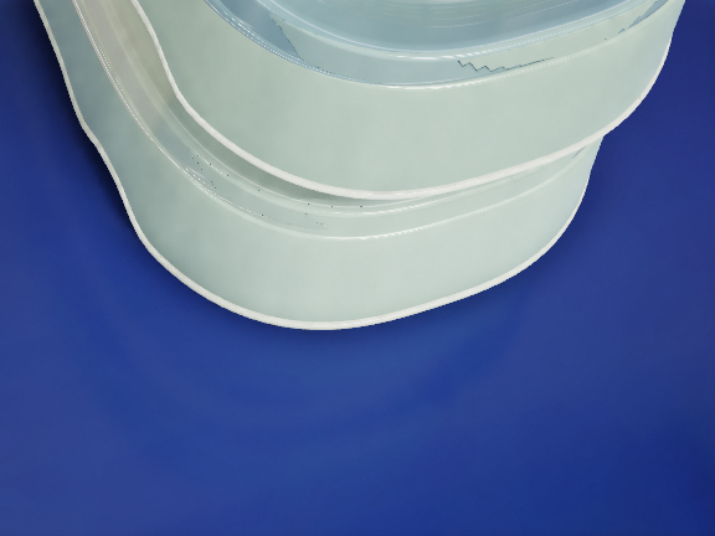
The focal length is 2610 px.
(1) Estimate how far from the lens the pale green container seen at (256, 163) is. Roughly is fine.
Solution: 40cm
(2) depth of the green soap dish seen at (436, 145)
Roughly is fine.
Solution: 39cm
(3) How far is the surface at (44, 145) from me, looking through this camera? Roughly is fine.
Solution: 45cm
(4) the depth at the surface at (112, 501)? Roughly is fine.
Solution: 43cm
